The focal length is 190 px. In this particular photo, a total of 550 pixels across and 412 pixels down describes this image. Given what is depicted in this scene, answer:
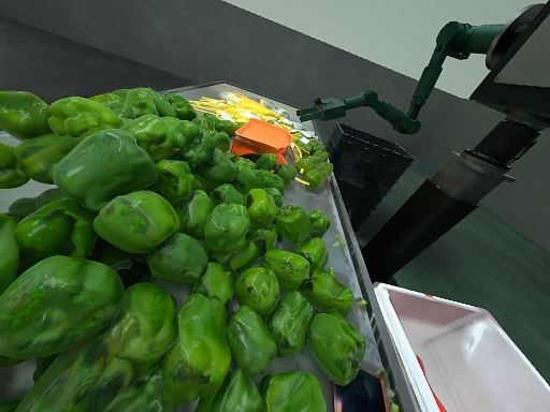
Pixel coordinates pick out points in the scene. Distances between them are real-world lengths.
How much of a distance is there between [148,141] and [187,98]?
122.8cm

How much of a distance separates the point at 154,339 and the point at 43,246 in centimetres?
14.8

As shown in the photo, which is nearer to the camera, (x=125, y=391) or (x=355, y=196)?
(x=125, y=391)

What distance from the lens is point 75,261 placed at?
177 mm

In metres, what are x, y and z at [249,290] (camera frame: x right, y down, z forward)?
(-0.041, 0.137, 0.301)

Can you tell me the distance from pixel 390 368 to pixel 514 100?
794 millimetres

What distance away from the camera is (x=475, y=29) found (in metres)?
0.698

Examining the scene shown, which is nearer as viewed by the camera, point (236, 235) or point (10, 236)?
point (10, 236)

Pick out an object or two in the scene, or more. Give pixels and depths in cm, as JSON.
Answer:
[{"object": "green bell pepper", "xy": [300, 224], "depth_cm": 43.1}]

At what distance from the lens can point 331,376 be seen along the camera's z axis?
279 millimetres

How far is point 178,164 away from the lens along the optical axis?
1.048ft

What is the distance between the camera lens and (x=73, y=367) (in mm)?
167

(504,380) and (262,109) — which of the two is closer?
(504,380)

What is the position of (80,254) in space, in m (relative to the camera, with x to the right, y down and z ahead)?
(-0.225, 0.056, 0.214)

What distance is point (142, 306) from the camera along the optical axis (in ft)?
0.725

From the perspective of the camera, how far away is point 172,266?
265 millimetres

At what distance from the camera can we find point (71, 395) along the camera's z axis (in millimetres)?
162

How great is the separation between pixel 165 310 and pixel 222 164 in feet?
0.993
